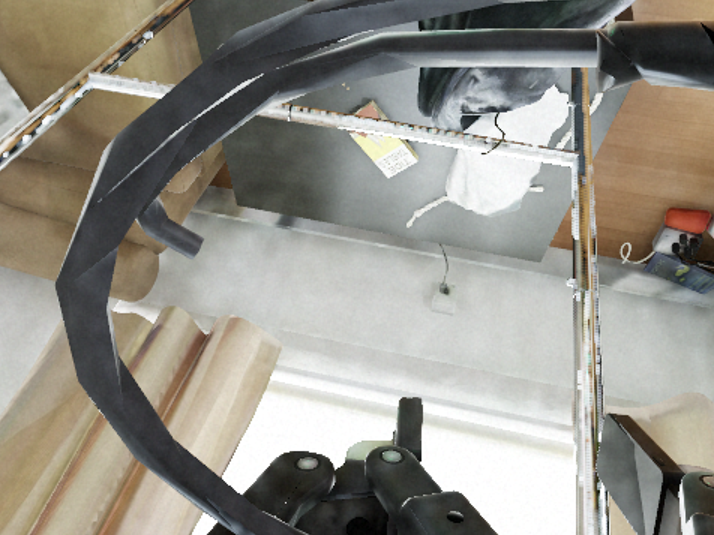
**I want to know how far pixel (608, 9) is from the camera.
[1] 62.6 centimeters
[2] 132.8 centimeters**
1

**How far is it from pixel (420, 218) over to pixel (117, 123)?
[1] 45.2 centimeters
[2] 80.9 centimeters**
2

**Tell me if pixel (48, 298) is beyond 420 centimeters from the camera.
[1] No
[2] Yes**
1

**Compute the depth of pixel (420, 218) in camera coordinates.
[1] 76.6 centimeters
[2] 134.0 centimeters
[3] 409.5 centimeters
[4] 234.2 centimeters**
2

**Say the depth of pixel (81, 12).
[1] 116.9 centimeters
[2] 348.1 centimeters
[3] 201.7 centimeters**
1

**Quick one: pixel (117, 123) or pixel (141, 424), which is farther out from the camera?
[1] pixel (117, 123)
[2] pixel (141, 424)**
1

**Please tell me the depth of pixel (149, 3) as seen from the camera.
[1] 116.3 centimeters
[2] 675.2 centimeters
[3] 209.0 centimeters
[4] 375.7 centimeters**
1

